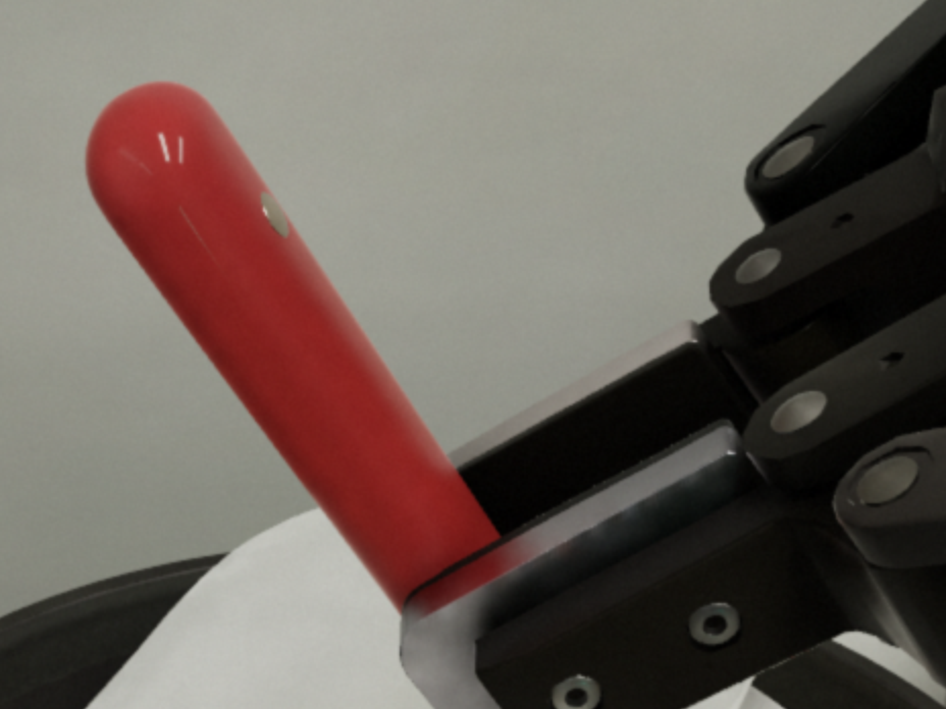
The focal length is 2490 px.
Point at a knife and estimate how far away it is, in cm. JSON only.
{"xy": [274, 278], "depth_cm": 22.1}
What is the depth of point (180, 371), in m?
0.847
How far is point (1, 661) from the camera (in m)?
0.655
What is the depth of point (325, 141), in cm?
82.0
